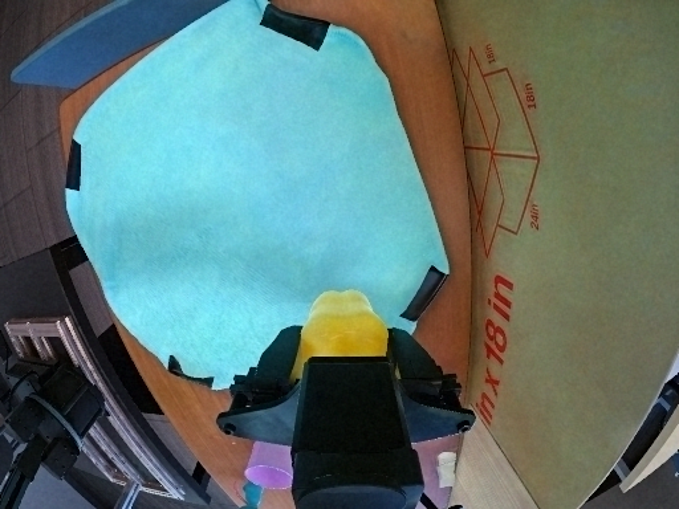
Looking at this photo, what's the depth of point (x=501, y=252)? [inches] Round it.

~7 in.

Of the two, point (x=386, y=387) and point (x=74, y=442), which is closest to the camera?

Point (x=386, y=387).

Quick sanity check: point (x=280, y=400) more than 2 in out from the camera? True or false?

True.

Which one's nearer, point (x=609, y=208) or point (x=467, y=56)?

Point (x=609, y=208).

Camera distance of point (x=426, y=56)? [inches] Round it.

~7 in.

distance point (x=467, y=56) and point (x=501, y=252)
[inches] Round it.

~5 in.

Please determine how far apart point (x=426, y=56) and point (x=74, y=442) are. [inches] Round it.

~20 in.

